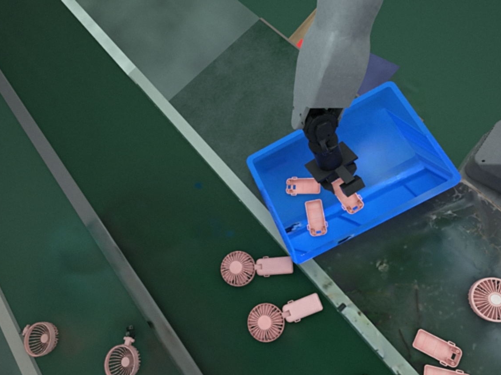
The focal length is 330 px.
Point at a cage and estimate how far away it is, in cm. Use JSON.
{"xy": [133, 360], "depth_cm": 87.1}
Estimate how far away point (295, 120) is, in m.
0.620
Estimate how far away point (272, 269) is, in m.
0.834
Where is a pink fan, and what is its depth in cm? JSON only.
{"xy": [270, 265], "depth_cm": 83.7}
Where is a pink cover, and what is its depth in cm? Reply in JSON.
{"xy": [303, 184], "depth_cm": 87.6}
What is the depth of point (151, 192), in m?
0.994
